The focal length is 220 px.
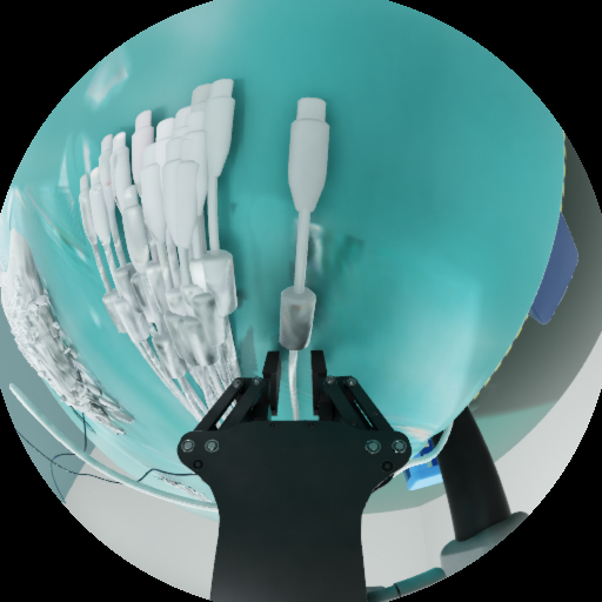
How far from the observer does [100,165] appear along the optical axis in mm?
71

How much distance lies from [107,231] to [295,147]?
0.118m

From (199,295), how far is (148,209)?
5.1cm

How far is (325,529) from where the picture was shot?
0.121 feet

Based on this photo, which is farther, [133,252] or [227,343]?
[227,343]

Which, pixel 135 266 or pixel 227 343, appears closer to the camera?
pixel 135 266

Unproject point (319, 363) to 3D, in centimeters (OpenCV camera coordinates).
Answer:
(1.0, 3.5, 11.6)

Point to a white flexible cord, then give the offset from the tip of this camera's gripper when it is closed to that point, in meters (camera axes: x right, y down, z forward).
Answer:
(200, 506), offset (-0.086, 0.147, -0.016)

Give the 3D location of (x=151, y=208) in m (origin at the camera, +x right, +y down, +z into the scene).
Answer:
(-0.071, -0.044, 0.079)

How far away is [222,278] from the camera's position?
97 millimetres

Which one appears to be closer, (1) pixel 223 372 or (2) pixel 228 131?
(2) pixel 228 131

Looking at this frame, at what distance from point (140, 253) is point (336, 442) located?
12.7 cm

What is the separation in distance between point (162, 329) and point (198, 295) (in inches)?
1.71

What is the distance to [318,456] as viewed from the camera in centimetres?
6.2

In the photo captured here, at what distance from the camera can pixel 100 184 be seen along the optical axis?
7.5cm

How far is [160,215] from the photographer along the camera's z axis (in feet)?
0.267

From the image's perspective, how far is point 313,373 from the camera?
11.0 cm

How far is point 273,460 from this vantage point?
61mm
